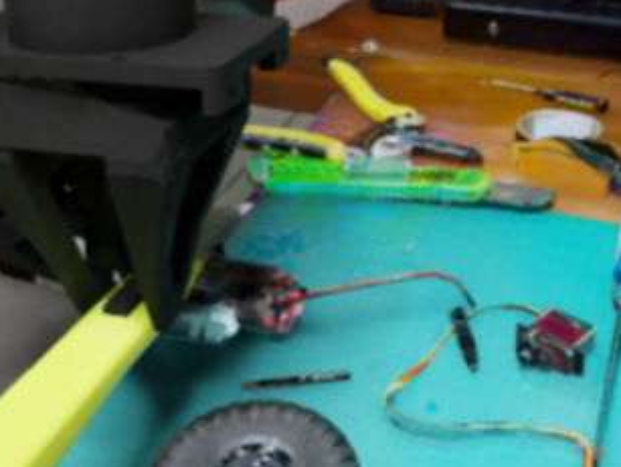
straight-line distance the surface at (272, 445) to the surface at (535, 174): 9.5 in
the surface at (330, 259) camera depth: 17.9 in
depth to the surface at (549, 282): 16.9 in
the surface at (549, 282) to the surface at (330, 259) dist: 4.1 in
depth of the surface at (215, 182): 12.0 in
the surface at (551, 229) distance from viewpoint: 18.1 in
the surface at (535, 174) observed depth: 19.6 in
